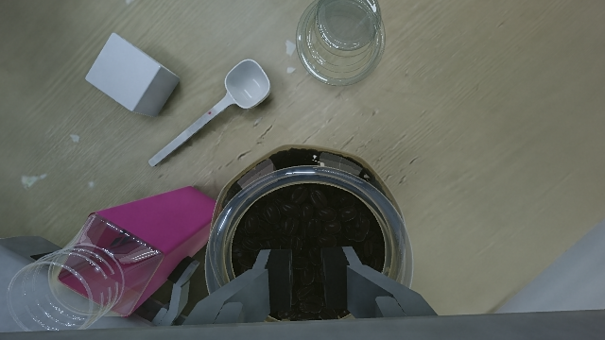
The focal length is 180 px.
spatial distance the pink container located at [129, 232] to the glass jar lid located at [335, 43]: 8.5 inches
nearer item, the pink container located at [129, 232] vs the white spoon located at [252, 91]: the pink container
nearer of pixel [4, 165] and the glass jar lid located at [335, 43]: the glass jar lid located at [335, 43]
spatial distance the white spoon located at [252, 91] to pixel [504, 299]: 16.4 inches
